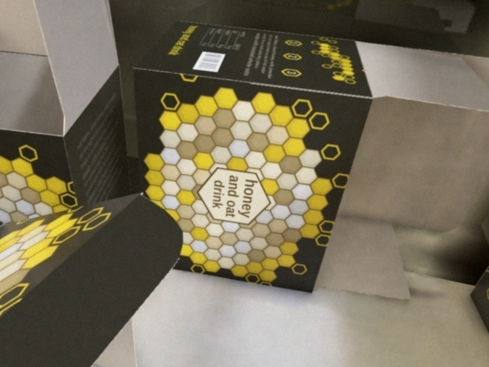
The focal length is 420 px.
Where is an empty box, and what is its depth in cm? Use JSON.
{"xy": [292, 143], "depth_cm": 20.8}
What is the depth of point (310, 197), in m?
0.225
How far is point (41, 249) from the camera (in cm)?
12.0
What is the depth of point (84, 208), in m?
0.141
